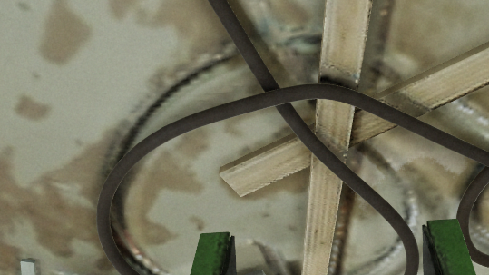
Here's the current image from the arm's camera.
Do we move right or left to line up with the dark cord at column 387, row 113?
A: left
B: right
B
Do we move right or left to line up with the short wooden batten at column 473, row 76?
A: right
B: left
A
Do we move right or left to line up with the spot at pixel column 466, row 191?
A: left
B: right
B
What is the remaining forward travel for the fingers to reach the short wooden batten at column 473, row 76?
A: 7.5 cm
B: 15.0 cm
B
The dark cord at column 387, row 113 is how far from the camera?
A: 29.8 cm
B: 61.4 cm
A
